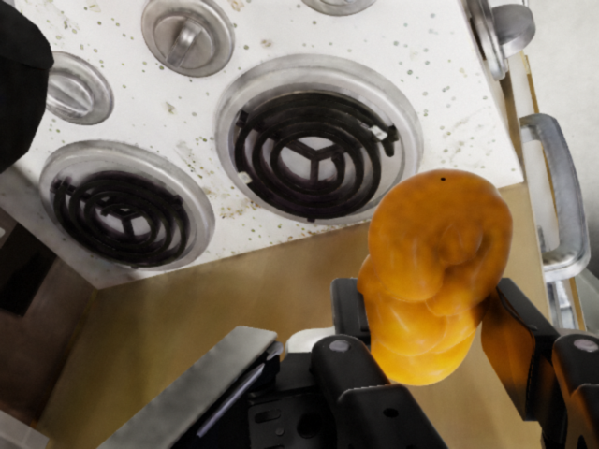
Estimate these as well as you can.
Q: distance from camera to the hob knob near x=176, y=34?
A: As far as I can tell, the hob knob near x=176, y=34 is 329 millimeters from the camera.
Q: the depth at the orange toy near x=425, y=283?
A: Along the camera's viewing axis, the orange toy near x=425, y=283 is 140 millimeters out.
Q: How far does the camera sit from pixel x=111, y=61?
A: Pixel x=111, y=61 sits 362 millimeters from the camera.
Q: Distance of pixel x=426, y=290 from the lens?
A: Pixel x=426, y=290 lies at roughly 142 millimeters from the camera.
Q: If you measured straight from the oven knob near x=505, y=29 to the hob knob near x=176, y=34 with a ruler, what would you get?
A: The Euclidean distance from the oven knob near x=505, y=29 to the hob knob near x=176, y=34 measures 196 millimeters.
